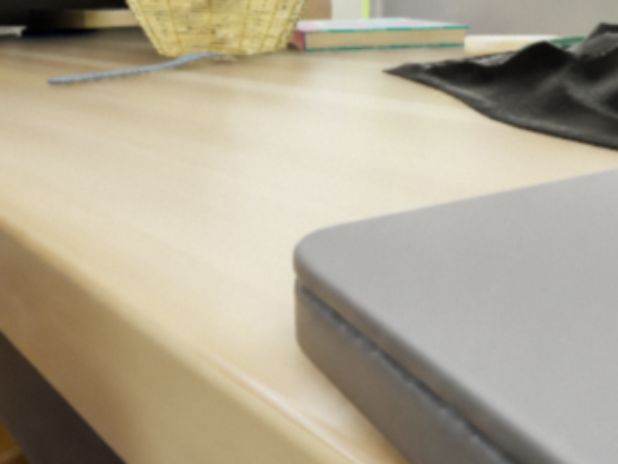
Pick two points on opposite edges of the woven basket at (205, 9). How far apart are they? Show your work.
True size ≈ 15.2 cm
Edges: (137, 22), (299, 16)
Size in the image = √((299 - 137)² + (22 - 16)²) = 162 px
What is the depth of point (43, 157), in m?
0.231
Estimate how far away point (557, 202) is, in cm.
11.8
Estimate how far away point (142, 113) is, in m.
0.314
